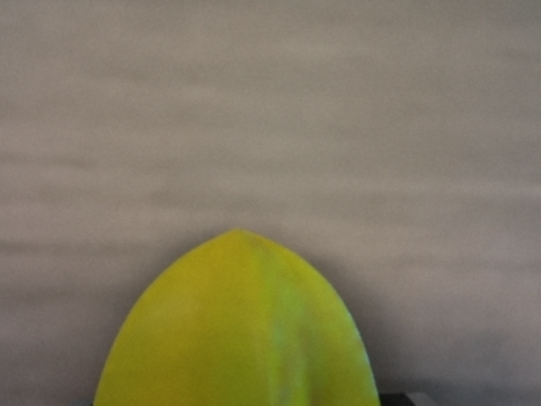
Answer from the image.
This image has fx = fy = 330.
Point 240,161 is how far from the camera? 4 inches
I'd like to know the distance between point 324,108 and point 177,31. 2 inches
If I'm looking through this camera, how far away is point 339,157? 4 inches
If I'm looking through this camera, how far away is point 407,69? 4 inches
